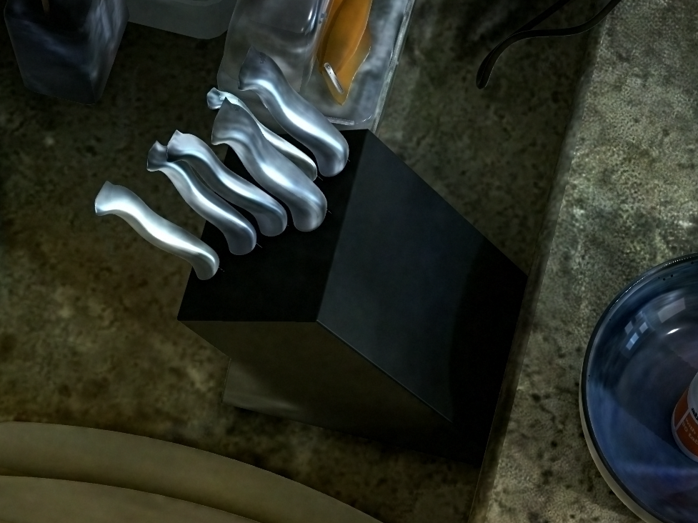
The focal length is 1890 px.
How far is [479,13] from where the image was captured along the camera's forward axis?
144.0cm

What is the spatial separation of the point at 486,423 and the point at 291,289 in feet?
0.67

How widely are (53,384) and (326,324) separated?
28.1 centimetres

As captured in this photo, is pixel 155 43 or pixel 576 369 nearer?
pixel 576 369

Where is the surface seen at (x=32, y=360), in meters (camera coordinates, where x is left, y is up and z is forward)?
(0.222, -0.069, 1.329)

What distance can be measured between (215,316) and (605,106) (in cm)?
31.8

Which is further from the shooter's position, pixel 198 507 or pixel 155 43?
pixel 155 43

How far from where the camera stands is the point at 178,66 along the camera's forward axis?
141.7 centimetres

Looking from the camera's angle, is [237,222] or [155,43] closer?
[237,222]

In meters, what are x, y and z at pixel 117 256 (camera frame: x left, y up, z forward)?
(0.166, 0.003, 1.359)

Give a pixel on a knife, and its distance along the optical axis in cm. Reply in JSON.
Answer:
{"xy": [305, 211], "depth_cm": 113.1}

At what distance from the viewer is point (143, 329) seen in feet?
4.39

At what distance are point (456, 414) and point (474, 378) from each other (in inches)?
1.25

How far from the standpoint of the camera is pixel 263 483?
1.28m

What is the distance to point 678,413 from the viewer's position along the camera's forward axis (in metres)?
1.16

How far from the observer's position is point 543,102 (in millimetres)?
1413

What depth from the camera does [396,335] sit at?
1.18 metres

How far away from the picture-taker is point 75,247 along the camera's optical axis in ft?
4.47
